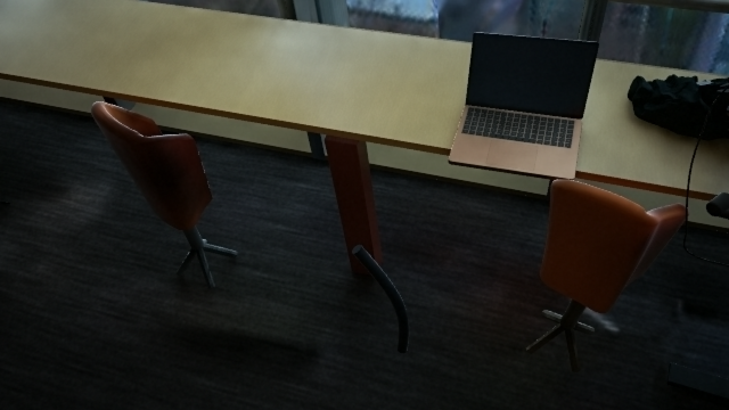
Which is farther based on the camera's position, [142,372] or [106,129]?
[142,372]

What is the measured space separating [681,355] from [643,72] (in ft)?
3.08

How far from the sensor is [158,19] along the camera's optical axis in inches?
91.18

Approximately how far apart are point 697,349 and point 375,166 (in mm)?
1361

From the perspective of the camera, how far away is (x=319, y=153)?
9.280 feet

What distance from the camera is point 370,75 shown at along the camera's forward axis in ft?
6.68

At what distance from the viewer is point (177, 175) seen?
204.1 centimetres

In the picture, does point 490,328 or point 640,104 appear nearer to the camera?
point 640,104

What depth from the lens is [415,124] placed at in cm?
188.9

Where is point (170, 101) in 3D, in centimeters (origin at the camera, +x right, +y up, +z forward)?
(-59.5, 31.6, 204.5)

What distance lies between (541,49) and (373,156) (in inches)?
44.55

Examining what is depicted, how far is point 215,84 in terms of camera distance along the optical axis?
81.69 inches

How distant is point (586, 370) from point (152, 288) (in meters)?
1.58

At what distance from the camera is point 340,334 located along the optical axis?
2339 mm

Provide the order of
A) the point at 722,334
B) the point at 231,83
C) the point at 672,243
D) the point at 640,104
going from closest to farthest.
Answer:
the point at 640,104 → the point at 231,83 → the point at 722,334 → the point at 672,243

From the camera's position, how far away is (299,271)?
2.52 m

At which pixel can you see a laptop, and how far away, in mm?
(499, 115), 1861 mm

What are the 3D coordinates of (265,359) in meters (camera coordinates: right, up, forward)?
(-0.340, -0.533, 2.305)
